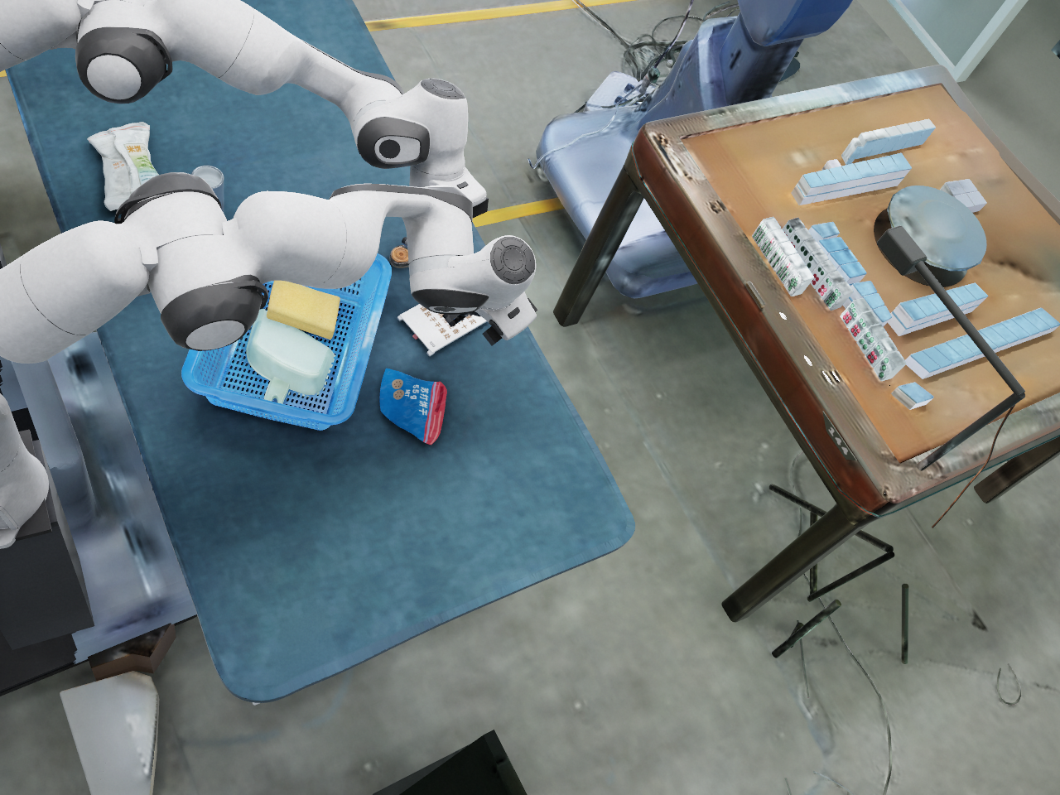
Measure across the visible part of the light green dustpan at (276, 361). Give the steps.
True size ≈ 14.7 cm
Edge pixels: (247, 344), (324, 389)
Size in the image = √((324 − 247)² + (389 − 344)²) = 89 px
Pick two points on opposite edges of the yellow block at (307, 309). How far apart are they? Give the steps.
True size ≈ 11.6 cm
Edge pixels: (269, 298), (337, 318)
Size in the image = √((337 − 269)² + (318 − 298)²) = 71 px
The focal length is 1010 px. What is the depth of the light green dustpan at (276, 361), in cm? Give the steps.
Distance from the camera = focal length × true size ÷ size in the image = 1010 × 14.7 ÷ 89 = 166.8 cm
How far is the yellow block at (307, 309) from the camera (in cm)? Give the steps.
Distance from the camera = focal length × true size ÷ size in the image = 1010 × 11.6 ÷ 71 = 165.0 cm
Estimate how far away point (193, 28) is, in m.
1.364
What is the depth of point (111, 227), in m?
1.115
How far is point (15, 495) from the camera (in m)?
1.408
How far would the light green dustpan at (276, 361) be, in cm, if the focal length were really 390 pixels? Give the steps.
Distance from the camera = focal length × true size ÷ size in the image = 390 × 14.7 ÷ 89 = 64.4 cm
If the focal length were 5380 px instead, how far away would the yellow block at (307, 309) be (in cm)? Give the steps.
Distance from the camera = focal length × true size ÷ size in the image = 5380 × 11.6 ÷ 71 = 879.0 cm
